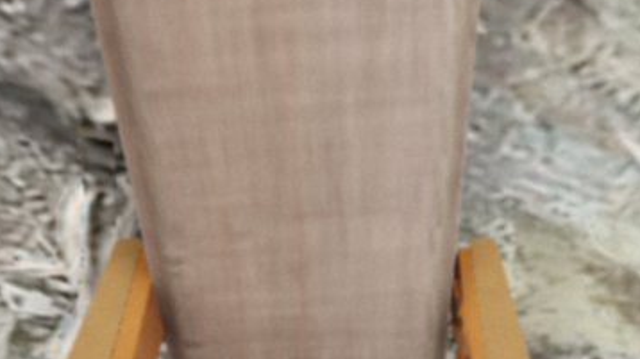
What distance separates the spot at (179, 166) from the camera? Report lengths in inches. Roughly is fine. -> ~4 in
From this vantage point, how far off is the spot at (129, 141)? Report lengths in inches. Roughly is fine. -> ~4 in
which one closer to camera, the spot at (630, 327) or the spot at (206, 134)? -> The spot at (206, 134)
depth from camera for the spot at (13, 252)
Report lengths in inches. Roughly is fine. -> ~7 in
Tell me if the spot at (483, 343) is nearer to the camera than 7 in. Yes or no? -> Yes
Is the spot at (58, 331) in excess of 10 in from the lens? Yes or no? -> No
I'm wondering how far the spot at (58, 331) is from the spot at (179, 166). Report lengths in inches. Roughly is fine. -> ~4 in
